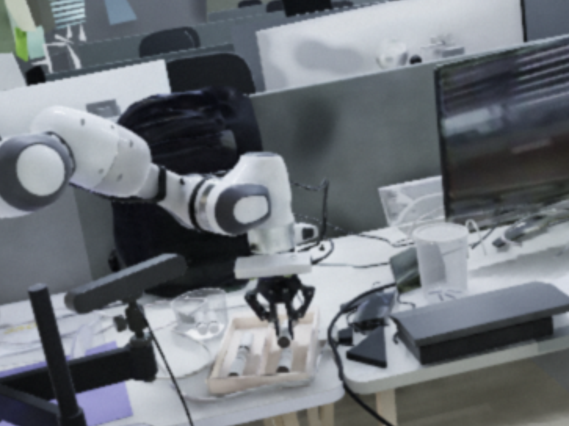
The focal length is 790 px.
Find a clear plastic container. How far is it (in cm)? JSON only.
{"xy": [436, 271], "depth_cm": 155.8}
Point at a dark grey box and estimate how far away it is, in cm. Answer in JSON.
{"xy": [511, 309], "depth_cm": 139.7}
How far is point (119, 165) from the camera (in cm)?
117.8
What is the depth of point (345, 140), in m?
2.052
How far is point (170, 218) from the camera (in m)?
1.824
